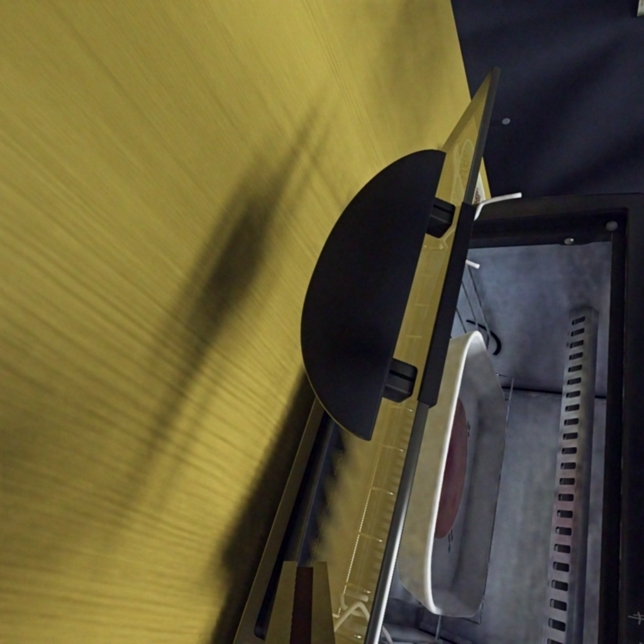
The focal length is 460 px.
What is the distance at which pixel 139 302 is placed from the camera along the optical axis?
0.198 meters

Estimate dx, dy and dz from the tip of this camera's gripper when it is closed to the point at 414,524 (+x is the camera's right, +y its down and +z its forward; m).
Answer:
(0.048, 0.019, 0.086)

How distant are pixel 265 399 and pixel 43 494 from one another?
0.129 metres

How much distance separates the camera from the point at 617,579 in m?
0.185

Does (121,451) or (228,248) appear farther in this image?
(228,248)

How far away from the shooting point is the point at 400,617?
388 millimetres

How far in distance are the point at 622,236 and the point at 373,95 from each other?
0.227 meters

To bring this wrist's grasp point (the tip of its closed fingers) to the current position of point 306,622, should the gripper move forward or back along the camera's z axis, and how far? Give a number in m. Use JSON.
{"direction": "back", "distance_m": 0.023}

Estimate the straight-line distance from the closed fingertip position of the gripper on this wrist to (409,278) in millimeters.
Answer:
99

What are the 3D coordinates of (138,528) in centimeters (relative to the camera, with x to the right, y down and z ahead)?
(-8.1, 9.1, 20.2)

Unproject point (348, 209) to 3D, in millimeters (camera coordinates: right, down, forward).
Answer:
(10, -43, 176)

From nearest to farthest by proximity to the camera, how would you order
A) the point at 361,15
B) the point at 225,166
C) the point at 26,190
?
the point at 26,190, the point at 225,166, the point at 361,15

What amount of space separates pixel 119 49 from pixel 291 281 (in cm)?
15.1

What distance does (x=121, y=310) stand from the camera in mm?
190

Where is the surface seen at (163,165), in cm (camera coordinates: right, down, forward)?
(-7.1, -7.1, 20.6)

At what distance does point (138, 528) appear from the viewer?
201 millimetres

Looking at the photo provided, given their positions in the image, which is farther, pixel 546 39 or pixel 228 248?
pixel 546 39

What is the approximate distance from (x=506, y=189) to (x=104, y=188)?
88.8 centimetres

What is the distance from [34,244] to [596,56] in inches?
41.24

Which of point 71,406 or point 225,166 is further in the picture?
point 225,166

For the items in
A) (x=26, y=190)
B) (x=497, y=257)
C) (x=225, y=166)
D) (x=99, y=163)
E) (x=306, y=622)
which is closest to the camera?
(x=306, y=622)

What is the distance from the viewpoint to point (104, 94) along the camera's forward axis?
7.11 inches

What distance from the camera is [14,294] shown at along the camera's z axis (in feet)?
0.511

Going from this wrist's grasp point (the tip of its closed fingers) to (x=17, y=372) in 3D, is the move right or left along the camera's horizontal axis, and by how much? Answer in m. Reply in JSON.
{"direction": "left", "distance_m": 0.100}

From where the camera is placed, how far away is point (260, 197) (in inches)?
10.40

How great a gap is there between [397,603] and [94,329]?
343mm

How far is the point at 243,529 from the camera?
262 mm
